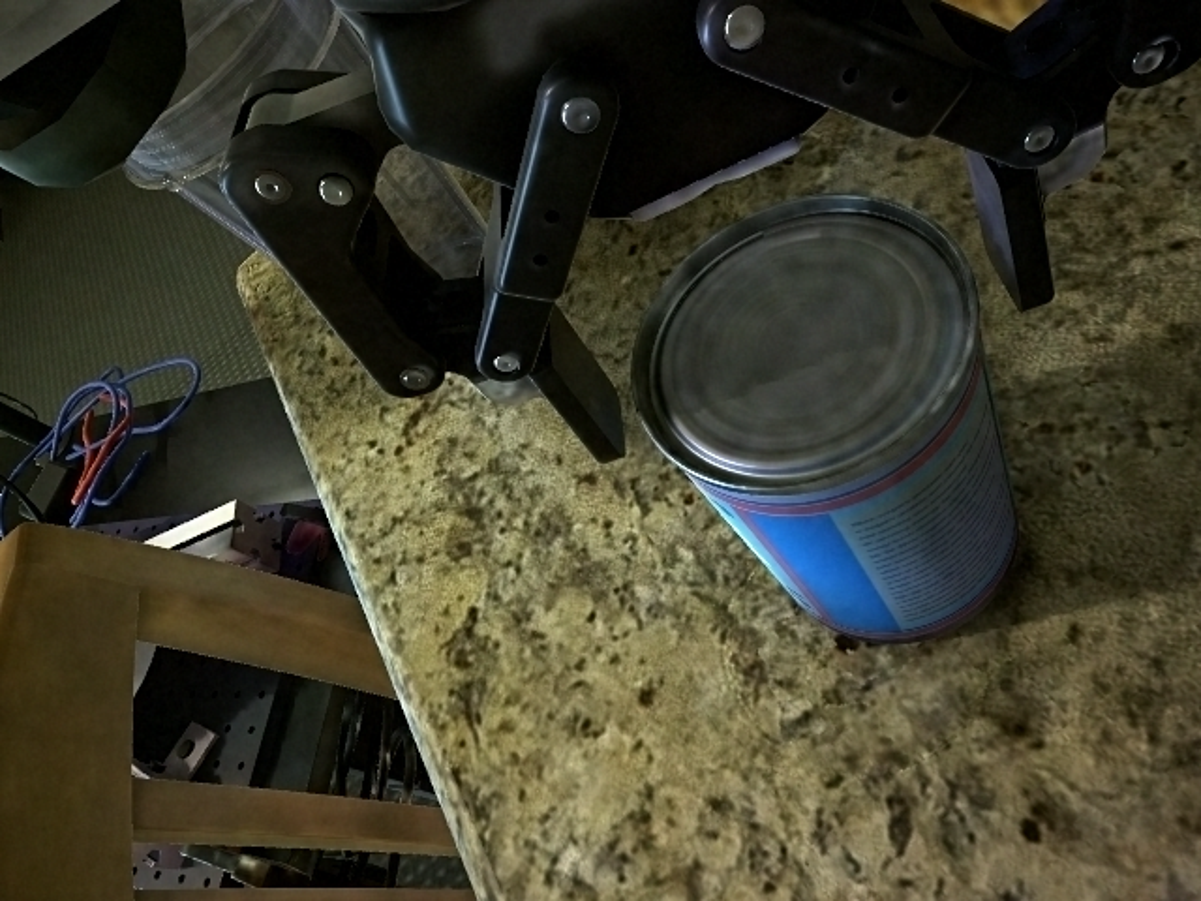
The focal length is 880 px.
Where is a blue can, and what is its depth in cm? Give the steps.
Position in the image: (873, 421)
Endpoints: (664, 454), (992, 395)
Size in pixels = √((992 - 664)² + (454 - 395)²) = 333 px
Physical size ≈ 6.9 cm
Depth = focal length × physical size / size in pixels = 880 × 6.9 / 333 = 18.2 cm
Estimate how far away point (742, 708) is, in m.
0.27
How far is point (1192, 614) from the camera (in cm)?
22.8
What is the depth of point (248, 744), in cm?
64.1
